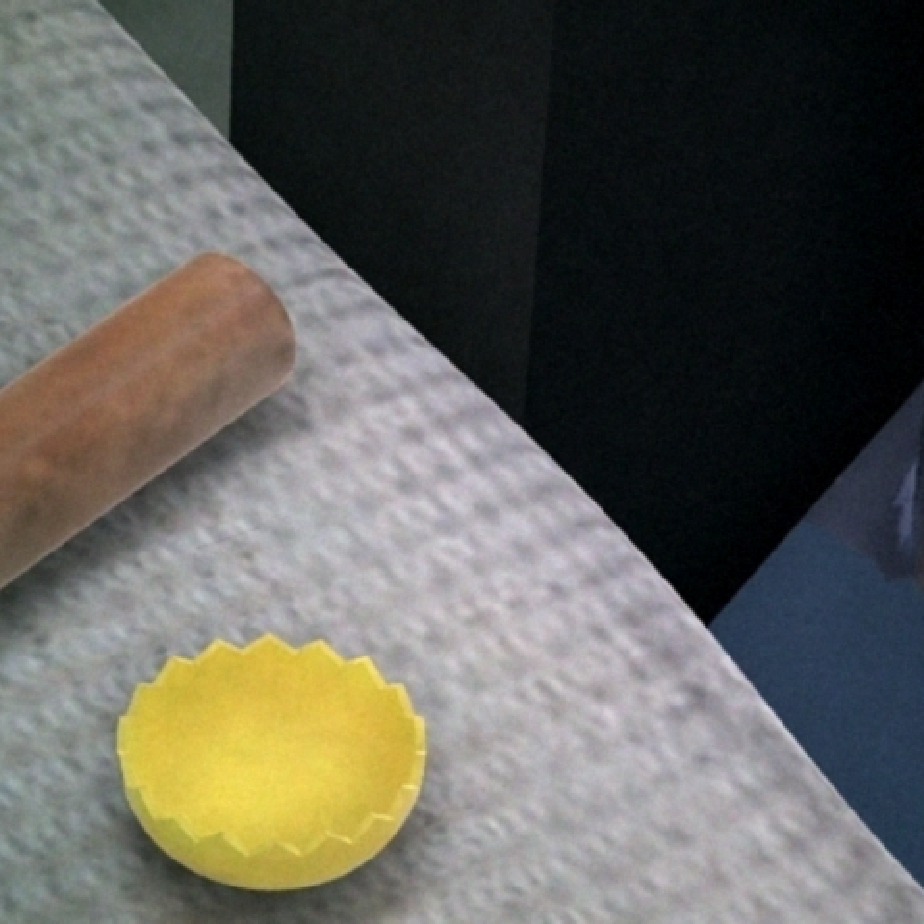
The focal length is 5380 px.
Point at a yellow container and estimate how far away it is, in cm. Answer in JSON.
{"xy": [235, 776], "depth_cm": 83.5}
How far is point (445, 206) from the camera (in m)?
1.132
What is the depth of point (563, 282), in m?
1.107
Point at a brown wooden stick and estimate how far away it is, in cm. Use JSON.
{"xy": [131, 399], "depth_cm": 87.1}
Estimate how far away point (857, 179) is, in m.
1.134
